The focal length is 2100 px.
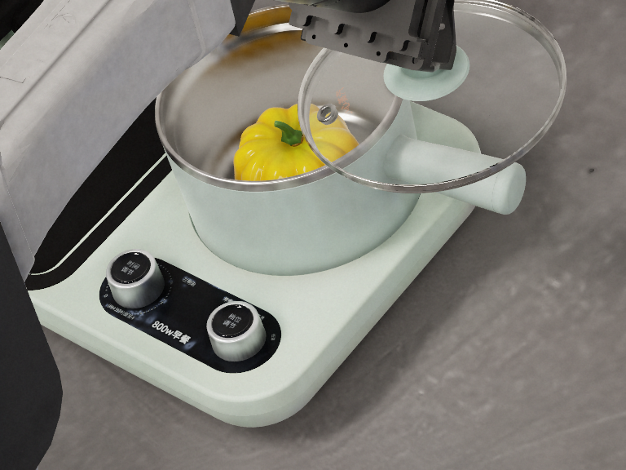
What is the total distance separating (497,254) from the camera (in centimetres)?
137.3

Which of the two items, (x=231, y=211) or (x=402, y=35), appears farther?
(x=231, y=211)

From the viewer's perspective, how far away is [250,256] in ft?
4.323

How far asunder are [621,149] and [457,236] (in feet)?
0.419

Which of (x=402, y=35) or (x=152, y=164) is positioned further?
(x=152, y=164)

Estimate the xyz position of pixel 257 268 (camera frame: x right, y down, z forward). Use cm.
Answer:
(-3.5, 2.1, 132.5)

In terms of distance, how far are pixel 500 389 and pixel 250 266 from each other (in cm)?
17.5

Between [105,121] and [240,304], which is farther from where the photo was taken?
[240,304]

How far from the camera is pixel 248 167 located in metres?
1.322

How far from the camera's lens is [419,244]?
132.4 centimetres

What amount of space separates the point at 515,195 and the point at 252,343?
0.183 metres

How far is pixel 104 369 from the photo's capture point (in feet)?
4.511

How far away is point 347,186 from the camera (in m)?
1.273

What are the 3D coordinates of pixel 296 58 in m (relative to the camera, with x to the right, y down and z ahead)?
(-0.011, -0.116, 1.385)

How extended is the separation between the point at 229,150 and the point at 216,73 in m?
0.061

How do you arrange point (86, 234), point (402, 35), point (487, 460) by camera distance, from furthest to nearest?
point (86, 234) → point (487, 460) → point (402, 35)

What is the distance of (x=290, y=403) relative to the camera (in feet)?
4.185

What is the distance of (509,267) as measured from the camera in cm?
136.4

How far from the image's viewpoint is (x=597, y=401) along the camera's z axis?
128.1 centimetres

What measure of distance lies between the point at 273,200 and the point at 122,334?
0.445ft

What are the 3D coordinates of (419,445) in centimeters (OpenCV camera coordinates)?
(6.5, 12.9, 128.5)

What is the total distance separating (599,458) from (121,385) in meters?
0.316

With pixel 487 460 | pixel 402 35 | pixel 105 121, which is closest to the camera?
pixel 105 121
